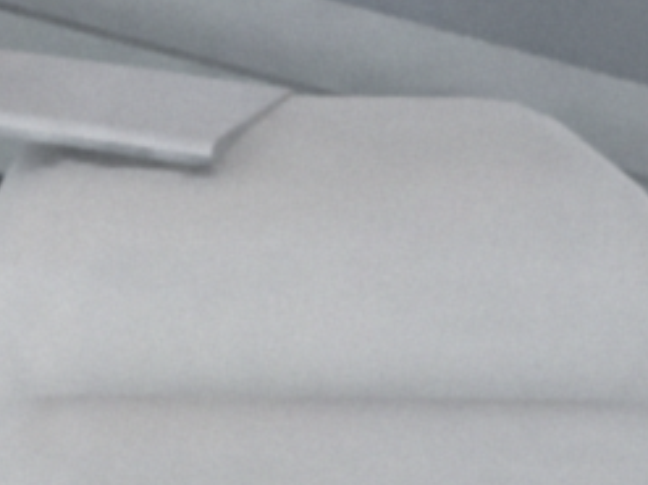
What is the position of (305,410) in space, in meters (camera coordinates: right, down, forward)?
(-0.001, 0.011, 0.111)

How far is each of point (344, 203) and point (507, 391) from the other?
18 mm

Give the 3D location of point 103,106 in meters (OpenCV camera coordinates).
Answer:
(-0.017, -0.010, 0.131)

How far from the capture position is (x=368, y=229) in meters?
0.118

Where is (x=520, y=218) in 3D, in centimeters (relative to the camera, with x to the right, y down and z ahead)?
(1.3, -0.2, 12.0)

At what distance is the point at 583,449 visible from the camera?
0.109 meters

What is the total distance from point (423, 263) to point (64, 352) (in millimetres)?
24

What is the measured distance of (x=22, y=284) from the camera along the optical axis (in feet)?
0.373

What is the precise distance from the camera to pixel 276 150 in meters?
0.128

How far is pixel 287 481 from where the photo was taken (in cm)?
10.6

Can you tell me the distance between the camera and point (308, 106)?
148 mm

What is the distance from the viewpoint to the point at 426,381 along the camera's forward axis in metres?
0.113

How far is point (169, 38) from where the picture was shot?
28.6 centimetres

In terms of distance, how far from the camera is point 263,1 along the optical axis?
28.6cm

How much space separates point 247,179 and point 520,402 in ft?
0.082
